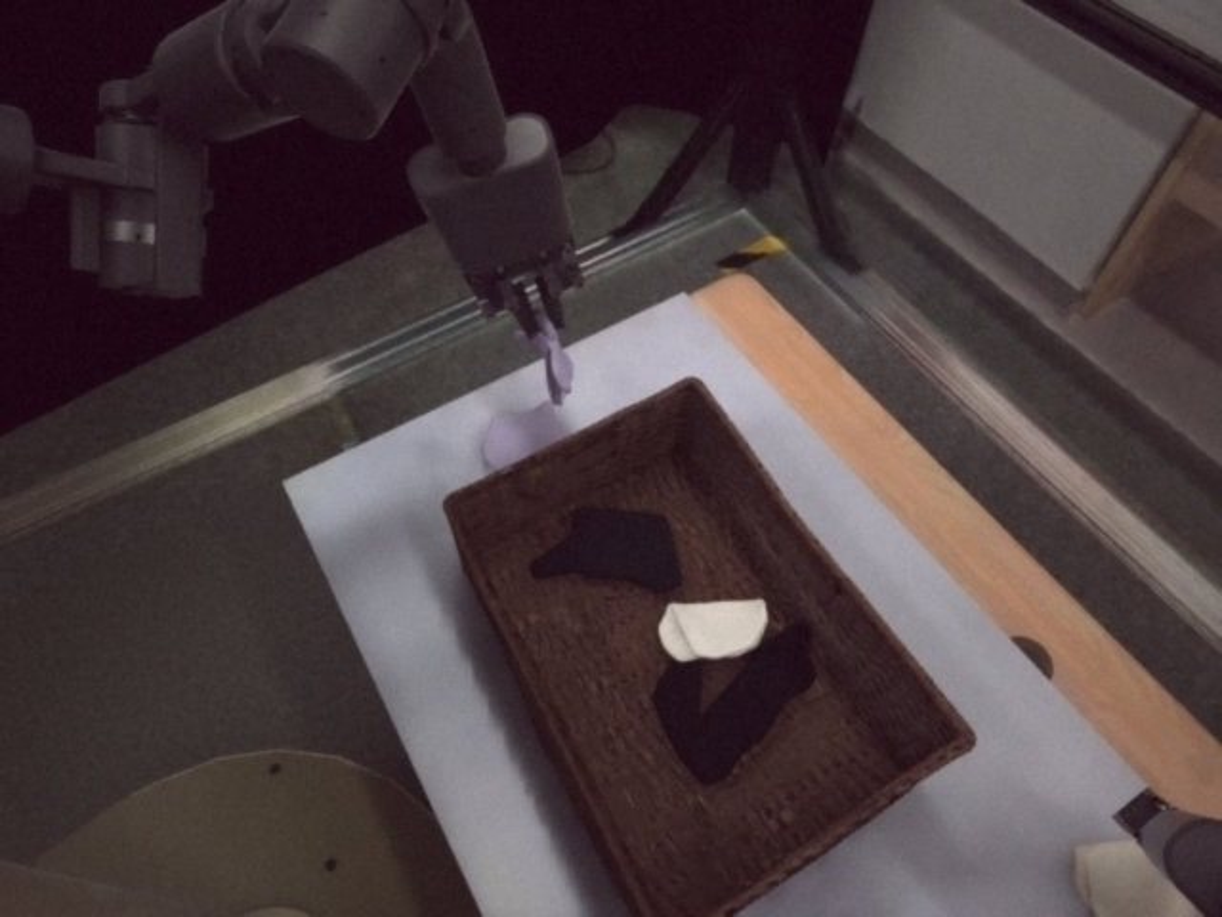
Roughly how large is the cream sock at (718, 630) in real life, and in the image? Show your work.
True size ≈ 9.5 cm
Opposite edges: (659, 633), (765, 628)
Size in the image = √((765 - 659)² + (633 - 628)²) = 106 px
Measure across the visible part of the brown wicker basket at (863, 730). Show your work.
True size ≈ 39.1 cm
Opposite edges: (548, 445), (824, 855)
Size in the image = √((824 - 548)² + (855 - 445)²) = 494 px
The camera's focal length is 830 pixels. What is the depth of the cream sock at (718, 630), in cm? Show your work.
Distance = focal length · true size / size in the image = 830 · 9.5 / 106 = 74.4 cm
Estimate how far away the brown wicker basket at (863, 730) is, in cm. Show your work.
Distance = focal length · true size / size in the image = 830 · 39.1 / 494 = 65.7 cm
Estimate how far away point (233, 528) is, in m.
1.536
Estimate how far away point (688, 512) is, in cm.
83.0
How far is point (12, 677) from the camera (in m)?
1.387
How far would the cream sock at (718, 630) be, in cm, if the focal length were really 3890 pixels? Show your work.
Distance = focal length · true size / size in the image = 3890 · 9.5 / 106 = 348.6 cm
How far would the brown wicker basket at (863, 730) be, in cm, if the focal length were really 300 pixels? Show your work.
Distance = focal length · true size / size in the image = 300 · 39.1 / 494 = 23.7 cm
